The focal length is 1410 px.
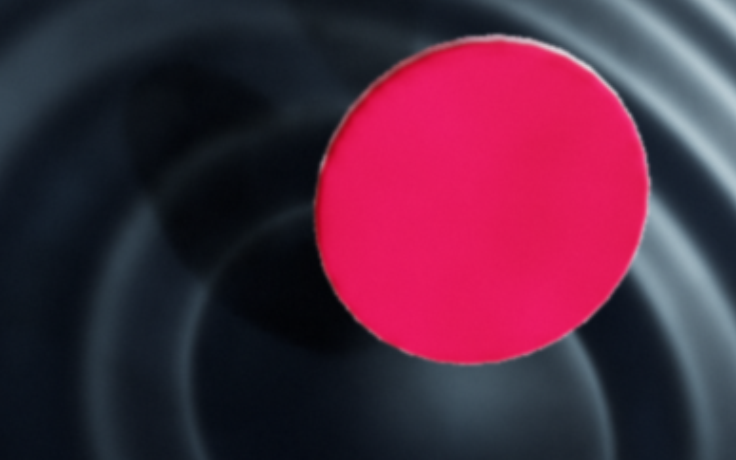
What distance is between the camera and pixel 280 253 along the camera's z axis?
0.20 metres

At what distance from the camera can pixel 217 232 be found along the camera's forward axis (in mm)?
198

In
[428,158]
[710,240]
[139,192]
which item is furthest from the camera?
[710,240]

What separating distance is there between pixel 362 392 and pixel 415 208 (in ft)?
0.11

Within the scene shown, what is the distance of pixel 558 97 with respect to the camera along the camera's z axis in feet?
0.54

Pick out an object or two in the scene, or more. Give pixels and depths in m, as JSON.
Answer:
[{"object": "red knobbed disc", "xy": [531, 215], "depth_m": 0.171}]

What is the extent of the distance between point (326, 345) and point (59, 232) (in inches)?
1.50

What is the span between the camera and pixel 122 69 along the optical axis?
201 millimetres

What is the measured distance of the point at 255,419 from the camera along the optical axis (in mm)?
186

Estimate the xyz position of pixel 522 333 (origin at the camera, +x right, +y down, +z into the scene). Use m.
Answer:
(0.019, 0.013, 0.178)

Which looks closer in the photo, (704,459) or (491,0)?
(704,459)

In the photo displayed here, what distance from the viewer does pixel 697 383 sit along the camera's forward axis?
8.55 inches

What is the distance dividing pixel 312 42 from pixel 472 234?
59 mm

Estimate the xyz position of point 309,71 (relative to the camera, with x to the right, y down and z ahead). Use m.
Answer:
(-0.009, -0.024, 0.216)

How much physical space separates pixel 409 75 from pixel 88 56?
0.06 m

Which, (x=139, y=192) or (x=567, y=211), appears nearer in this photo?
(x=567, y=211)

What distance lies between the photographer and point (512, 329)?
0.582 feet

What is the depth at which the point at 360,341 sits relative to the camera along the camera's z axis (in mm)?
198
